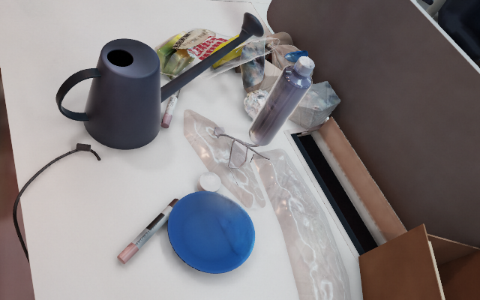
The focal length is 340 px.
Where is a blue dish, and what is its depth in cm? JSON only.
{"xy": [207, 232], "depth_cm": 60.8}
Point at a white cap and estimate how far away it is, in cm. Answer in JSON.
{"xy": [214, 186], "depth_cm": 64.6}
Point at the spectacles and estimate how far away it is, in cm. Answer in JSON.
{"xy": [241, 157], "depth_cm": 68.0}
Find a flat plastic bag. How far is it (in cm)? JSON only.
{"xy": [318, 258], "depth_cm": 63.9}
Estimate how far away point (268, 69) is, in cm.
79.1
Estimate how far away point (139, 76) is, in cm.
53.9
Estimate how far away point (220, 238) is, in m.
0.611
